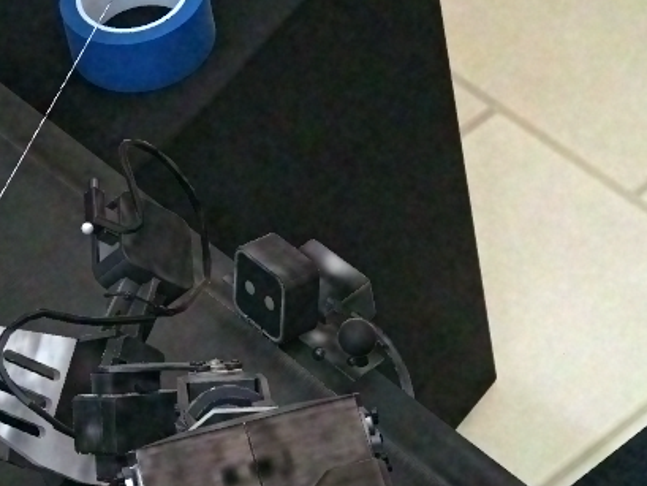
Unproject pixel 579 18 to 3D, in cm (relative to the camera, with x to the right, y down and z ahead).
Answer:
(22.9, -20.1, 339.2)

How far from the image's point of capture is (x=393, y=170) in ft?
9.280

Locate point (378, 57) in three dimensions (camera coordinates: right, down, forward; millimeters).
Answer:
(40, -135, 2750)

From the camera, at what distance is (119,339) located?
1.838 metres

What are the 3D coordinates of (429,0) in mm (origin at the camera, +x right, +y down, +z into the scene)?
(78, -178, 2784)

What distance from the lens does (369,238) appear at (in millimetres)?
2835

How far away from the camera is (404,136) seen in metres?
2.825

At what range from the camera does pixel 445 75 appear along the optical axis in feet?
9.335

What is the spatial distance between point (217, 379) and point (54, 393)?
0.141 m

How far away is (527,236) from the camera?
126.65 inches

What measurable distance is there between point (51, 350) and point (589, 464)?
123.8 centimetres

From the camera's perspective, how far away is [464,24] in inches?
134.12

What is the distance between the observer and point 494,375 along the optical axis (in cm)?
309.9

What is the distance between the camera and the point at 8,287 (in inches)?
86.52

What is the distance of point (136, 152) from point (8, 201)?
30.9cm
